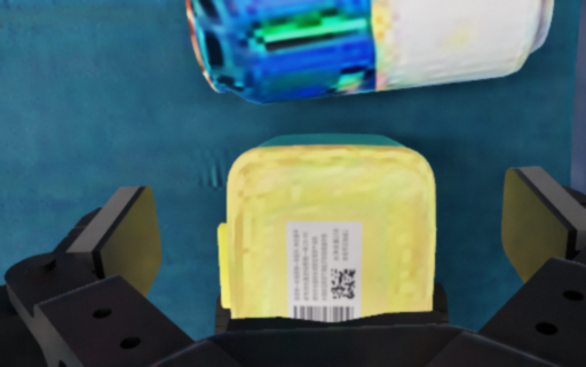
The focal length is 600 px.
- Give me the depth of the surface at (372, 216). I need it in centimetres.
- Approximately 19.7 cm
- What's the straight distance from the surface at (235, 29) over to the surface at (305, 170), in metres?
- Approximately 0.050 m
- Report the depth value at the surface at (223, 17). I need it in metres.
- Approximately 0.189 m
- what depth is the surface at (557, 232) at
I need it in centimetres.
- Approximately 11.2 cm
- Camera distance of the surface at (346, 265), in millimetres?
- Approximately 203 mm
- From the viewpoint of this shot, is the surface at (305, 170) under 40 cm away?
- Yes
